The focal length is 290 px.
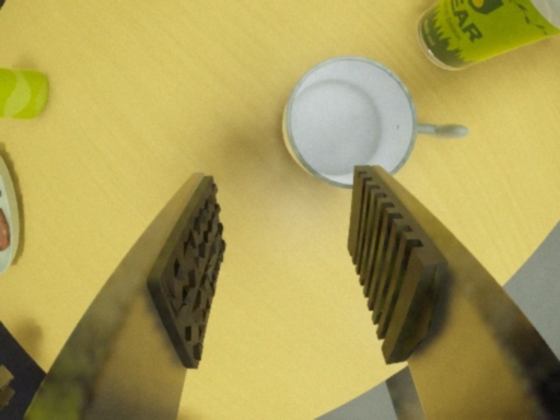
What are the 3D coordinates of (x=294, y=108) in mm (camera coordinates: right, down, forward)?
(13, -87, 236)

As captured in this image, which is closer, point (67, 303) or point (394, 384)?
point (67, 303)

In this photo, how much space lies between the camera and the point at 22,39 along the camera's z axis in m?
0.227

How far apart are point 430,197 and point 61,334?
553 mm

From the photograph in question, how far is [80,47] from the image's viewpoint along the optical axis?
0.765ft

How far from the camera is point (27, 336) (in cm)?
35.2

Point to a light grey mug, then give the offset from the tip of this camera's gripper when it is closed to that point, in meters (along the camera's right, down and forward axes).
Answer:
(357, 129), offset (0.066, -0.071, 0.165)

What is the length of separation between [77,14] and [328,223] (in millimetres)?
382

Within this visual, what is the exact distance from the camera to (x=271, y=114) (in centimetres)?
24.7

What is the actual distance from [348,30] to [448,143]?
0.480 ft

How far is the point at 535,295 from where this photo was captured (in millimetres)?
1094

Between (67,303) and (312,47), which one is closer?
(312,47)

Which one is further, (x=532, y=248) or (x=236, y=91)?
(x=532, y=248)

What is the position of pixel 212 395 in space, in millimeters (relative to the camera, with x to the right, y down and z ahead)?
(-96, 264, 339)

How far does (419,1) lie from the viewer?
209 millimetres

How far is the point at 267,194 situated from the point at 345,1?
20.3 centimetres

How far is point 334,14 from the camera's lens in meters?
0.220

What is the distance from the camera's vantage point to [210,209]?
2.52 inches
